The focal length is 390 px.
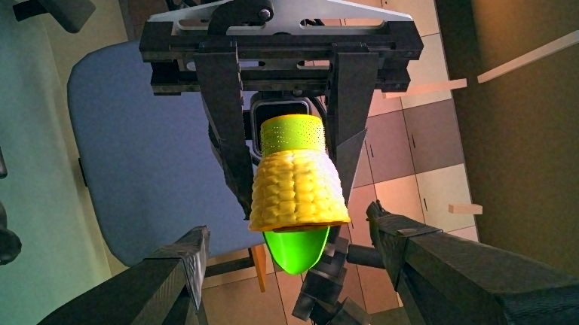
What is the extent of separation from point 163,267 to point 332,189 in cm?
6.2

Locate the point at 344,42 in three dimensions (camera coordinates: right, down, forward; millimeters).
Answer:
(29, -64, 208)

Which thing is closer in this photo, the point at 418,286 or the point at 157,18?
the point at 418,286

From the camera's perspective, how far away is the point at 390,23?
0.221m

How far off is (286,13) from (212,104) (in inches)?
2.95

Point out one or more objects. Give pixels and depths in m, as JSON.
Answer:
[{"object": "yellow corn", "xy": [301, 194], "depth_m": 0.134}]

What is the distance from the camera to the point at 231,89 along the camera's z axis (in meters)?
0.179

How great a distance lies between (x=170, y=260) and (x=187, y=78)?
5.38 inches

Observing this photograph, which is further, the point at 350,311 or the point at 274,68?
the point at 350,311

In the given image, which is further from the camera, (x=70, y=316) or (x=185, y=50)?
(x=185, y=50)

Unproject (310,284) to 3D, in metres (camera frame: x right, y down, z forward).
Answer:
(0.027, 0.153, 0.491)

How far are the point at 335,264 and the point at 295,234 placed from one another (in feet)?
1.053

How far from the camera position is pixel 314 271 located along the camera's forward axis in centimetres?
48.5

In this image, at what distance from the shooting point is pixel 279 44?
0.208 metres

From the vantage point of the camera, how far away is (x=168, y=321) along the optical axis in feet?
0.381

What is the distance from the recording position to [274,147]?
14.6 cm

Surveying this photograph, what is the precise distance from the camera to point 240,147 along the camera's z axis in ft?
0.551

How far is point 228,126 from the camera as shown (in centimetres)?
17.2
